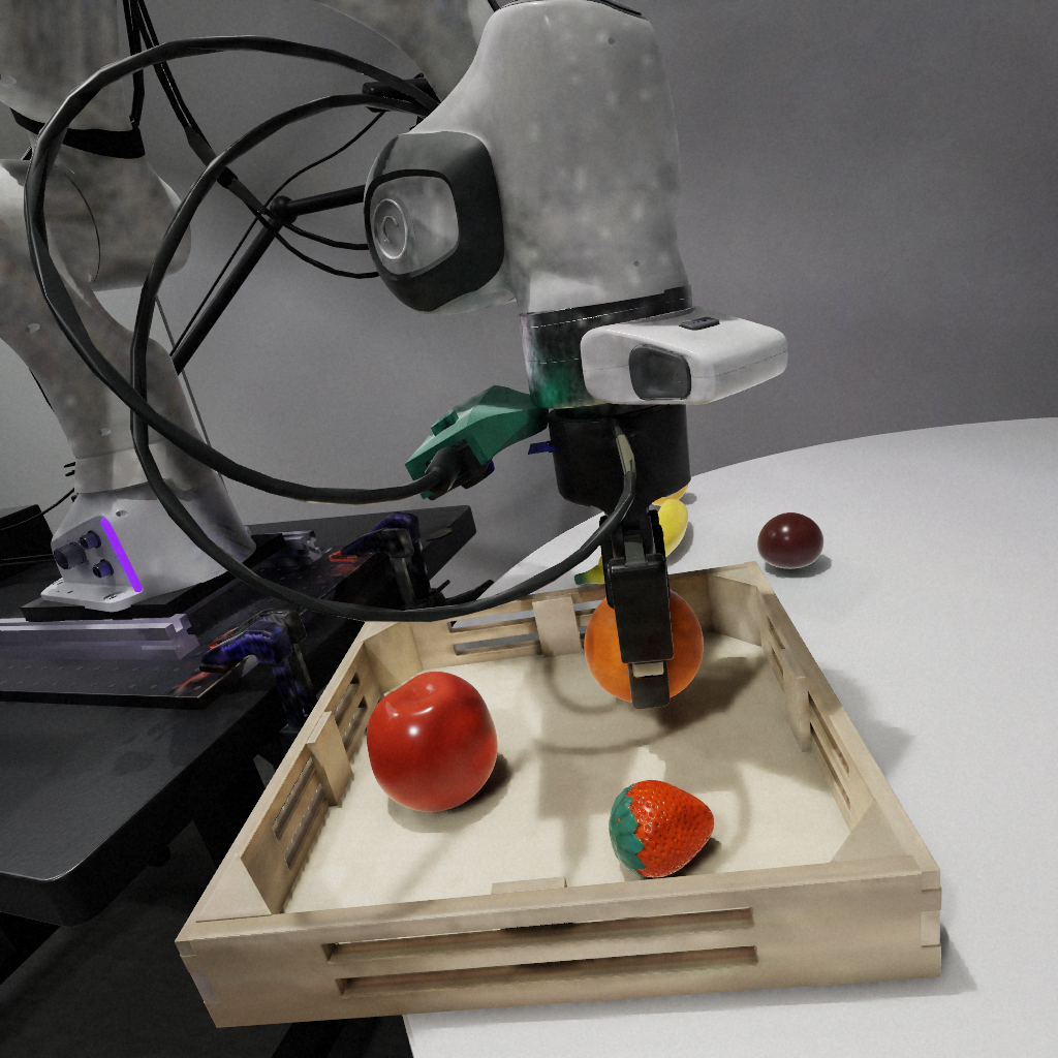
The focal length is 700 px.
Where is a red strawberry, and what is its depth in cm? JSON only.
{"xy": [652, 812], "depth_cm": 31.4}
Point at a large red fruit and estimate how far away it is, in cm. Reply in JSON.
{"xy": [457, 748], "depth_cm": 37.2}
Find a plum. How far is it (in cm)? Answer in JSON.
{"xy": [779, 549], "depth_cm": 58.1}
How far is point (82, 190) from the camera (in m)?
0.590
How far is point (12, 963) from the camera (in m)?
1.207
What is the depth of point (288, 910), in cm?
34.9
